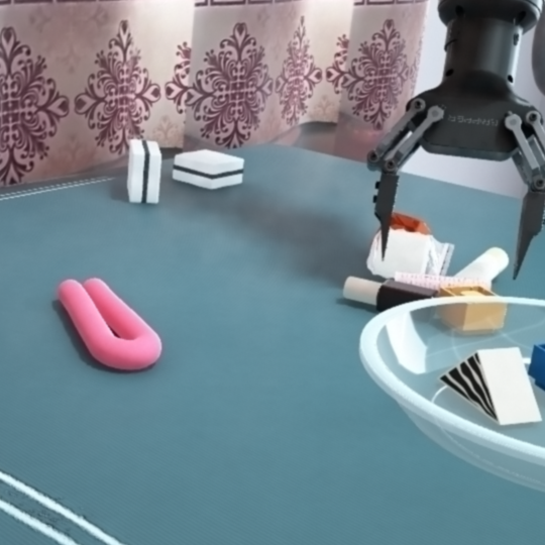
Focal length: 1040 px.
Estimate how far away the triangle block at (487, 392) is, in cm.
57.5
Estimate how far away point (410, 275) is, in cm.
72.4
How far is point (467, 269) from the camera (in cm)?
76.5
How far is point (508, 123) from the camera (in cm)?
70.6
